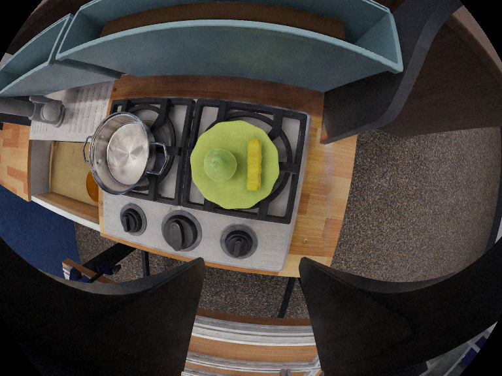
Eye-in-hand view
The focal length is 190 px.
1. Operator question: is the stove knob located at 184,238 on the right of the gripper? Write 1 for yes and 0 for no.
0
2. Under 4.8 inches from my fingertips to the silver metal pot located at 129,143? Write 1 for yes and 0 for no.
0
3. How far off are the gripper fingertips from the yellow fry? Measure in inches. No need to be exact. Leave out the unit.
4
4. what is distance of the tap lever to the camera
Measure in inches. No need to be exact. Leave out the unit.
7
